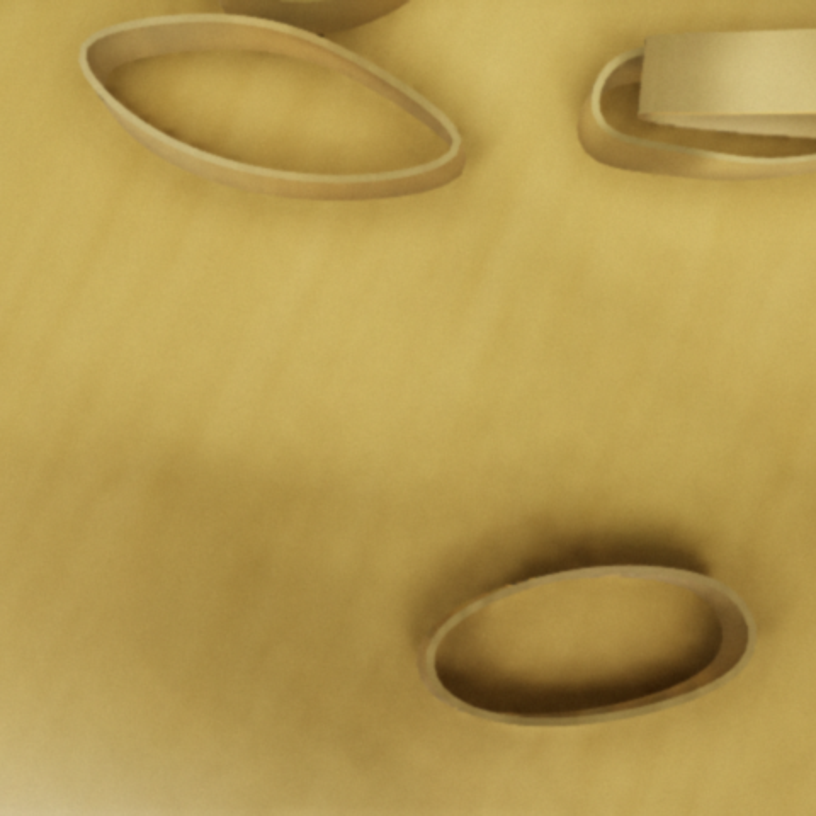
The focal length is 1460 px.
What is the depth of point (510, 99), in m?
0.255
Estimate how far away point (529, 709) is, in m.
0.239
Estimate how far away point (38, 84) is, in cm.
25.5
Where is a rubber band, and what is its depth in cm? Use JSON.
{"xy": [621, 145], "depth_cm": 24.2}
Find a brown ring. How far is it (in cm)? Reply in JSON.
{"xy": [743, 643], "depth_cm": 22.9}
